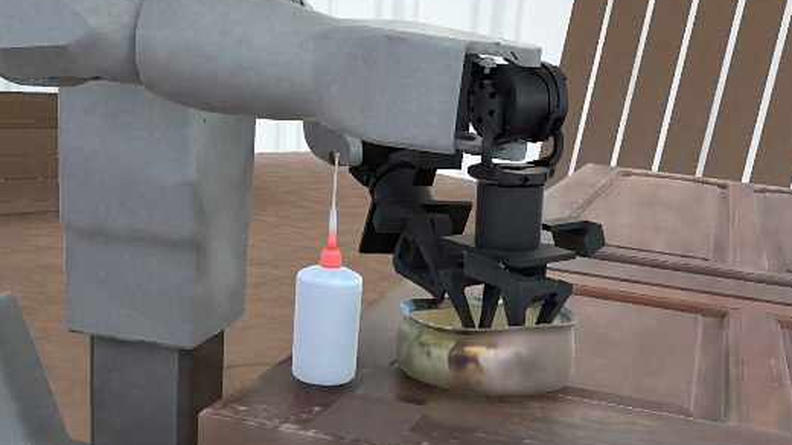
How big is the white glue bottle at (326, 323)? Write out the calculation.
Real size ≈ 9.6 cm
Endpoints: (323, 385), (330, 268)
Apparent size = √((330 - 323)² + (385 - 268)²) = 117 px
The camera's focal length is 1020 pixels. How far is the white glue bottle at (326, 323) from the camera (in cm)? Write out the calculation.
Distance = focal length × real size / apparent size = 1020 × 9.6 / 117 = 83.7 cm
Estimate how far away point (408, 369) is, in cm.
87.3
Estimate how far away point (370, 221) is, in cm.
97.7
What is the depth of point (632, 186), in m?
2.447
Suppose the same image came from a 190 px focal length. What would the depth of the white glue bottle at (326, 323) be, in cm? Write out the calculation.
Distance = focal length × real size / apparent size = 190 × 9.6 / 117 = 15.6 cm
